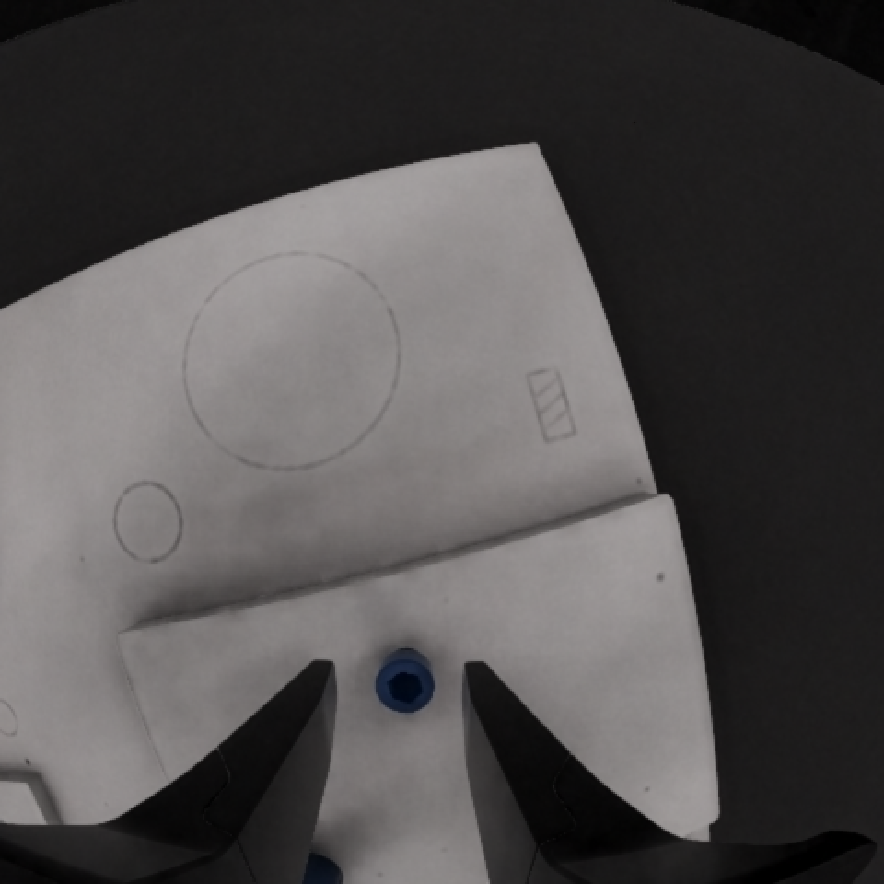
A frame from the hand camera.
Operator: Robot self-check: advance 0.11 metres in gripper direction; still short of pixel (763, 505)?
Robot: no
Operator: Is pixel (866, 212) less than 0.51 metres away from the gripper tips or not?
Robot: yes
Operator: Please estimate how far pixel (151, 584) lies ahead of the gripper tips along its pointing axis.
Robot: Roughly 0.036 metres.
Operator: I need to point straight at pixel (763, 505). How much left/right, how much up/down?
Robot: Move the gripper 0.113 metres to the right and 0.017 metres up.
Operator: Right or left: which way to slide the gripper toward pixel (151, 584)?
Robot: Hmm, left.
